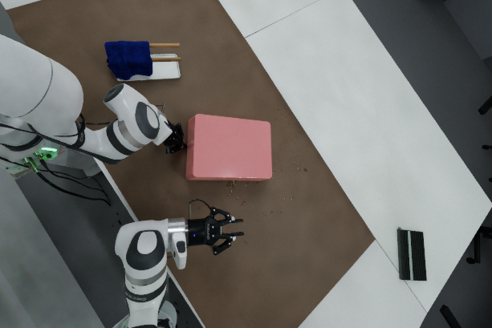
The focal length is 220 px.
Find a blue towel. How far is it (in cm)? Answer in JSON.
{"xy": [126, 61], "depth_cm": 76.6}
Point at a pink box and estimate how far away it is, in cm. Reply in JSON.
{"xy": [207, 136], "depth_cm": 78.6}
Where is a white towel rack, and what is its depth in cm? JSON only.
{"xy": [170, 70], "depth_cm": 91.7}
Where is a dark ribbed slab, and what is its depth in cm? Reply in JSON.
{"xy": [411, 263], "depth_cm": 103.8}
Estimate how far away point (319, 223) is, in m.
0.967
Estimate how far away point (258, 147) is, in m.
0.845
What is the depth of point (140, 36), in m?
0.920
